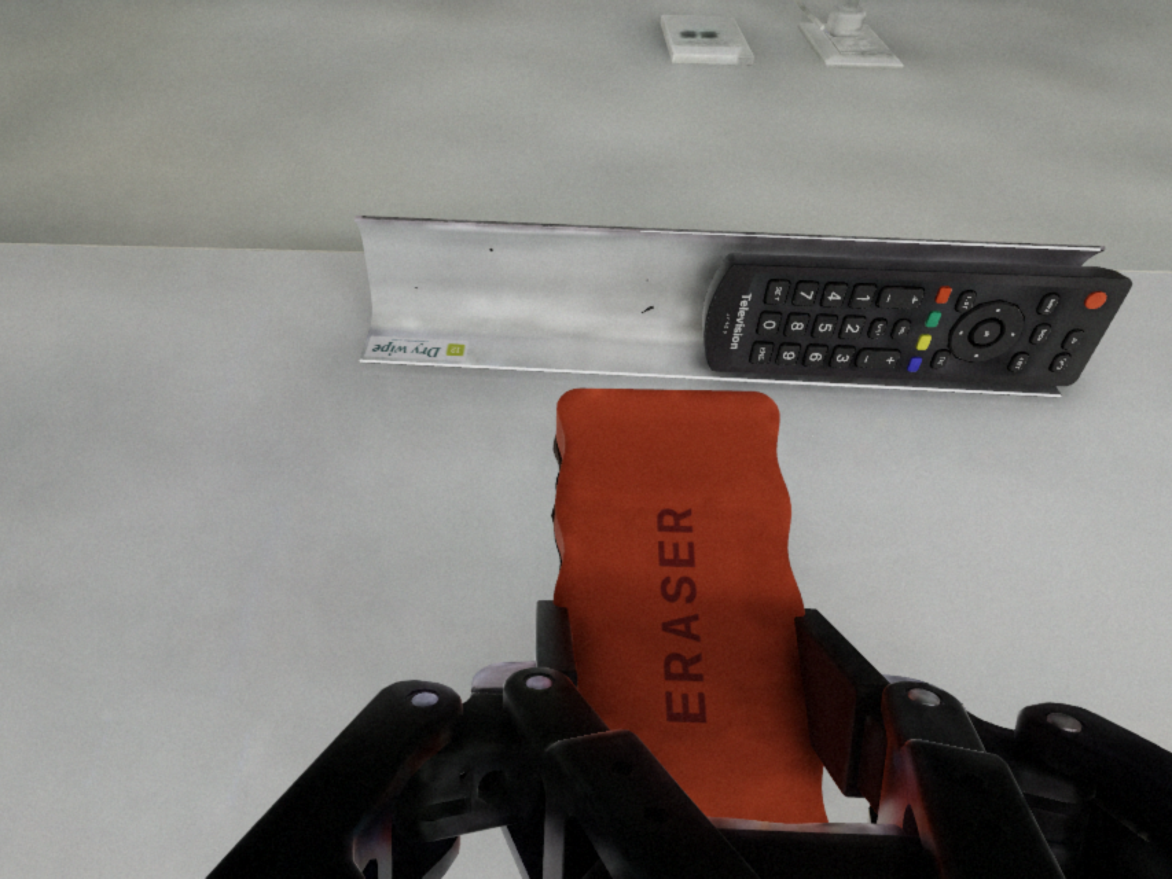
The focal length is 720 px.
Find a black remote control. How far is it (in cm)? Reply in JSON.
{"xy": [805, 291], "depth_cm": 29.0}
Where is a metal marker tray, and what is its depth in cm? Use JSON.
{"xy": [623, 312], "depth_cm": 33.4}
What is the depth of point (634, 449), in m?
0.173
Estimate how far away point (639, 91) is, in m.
0.613
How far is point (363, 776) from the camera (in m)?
0.093
